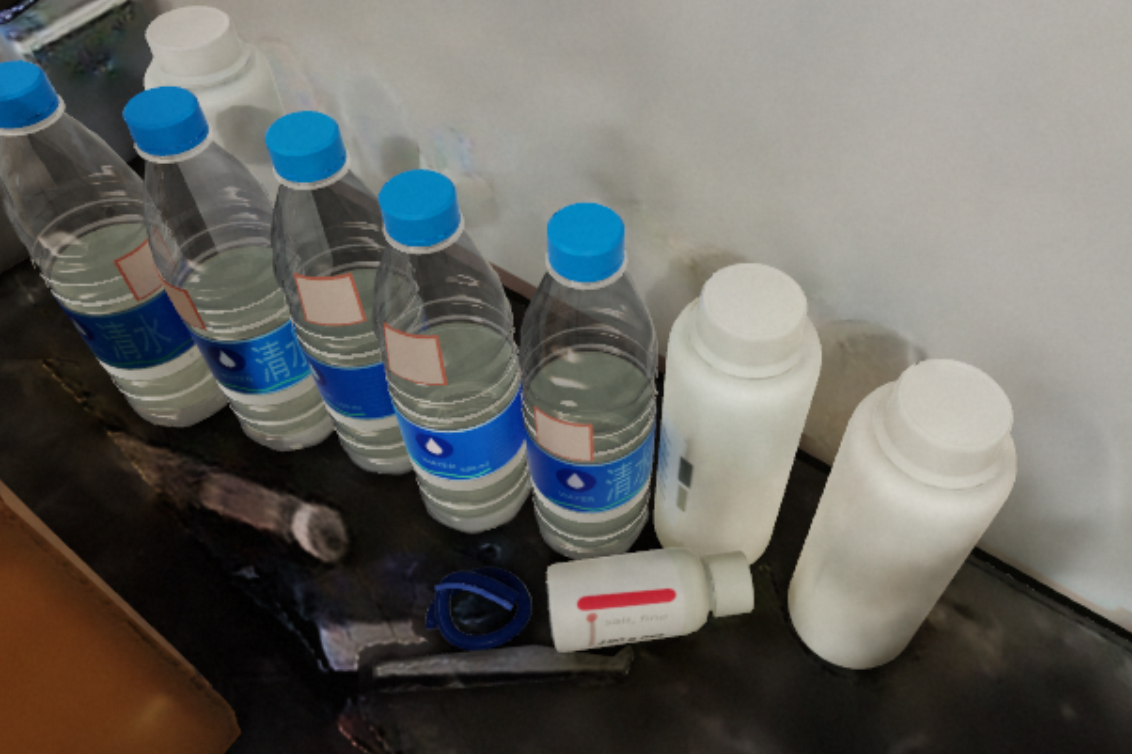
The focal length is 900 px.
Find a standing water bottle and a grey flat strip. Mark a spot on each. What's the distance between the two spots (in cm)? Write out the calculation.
Standing water bottle: at (472, 378), depth ~ 39.5 cm
Grey flat strip: at (550, 666), depth ~ 45.0 cm
Difference across the image ~ 14.9 cm
Depth difference = 45.0 - 39.5 = 5.5 cm
Straight-line distance = sqrt(difference across the image**2 + depth difference**2) = sqrt(14.9**2 + 5.5**2) = 15.9 cm
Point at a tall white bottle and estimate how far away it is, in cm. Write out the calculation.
Position in the image: (860, 581)
Edge pixels: (832, 468), (966, 557)
Span in the image = sqrt((966 - 832)**2 + (557 - 468)**2) = 161 px
Actual span ~ 6.3 cm
Distance = focal length * actual span / span in the image = 900 * 6.3 / 161 = 35.2 cm
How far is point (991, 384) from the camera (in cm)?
34.0
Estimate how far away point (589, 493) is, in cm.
42.6
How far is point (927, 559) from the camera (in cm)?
36.0
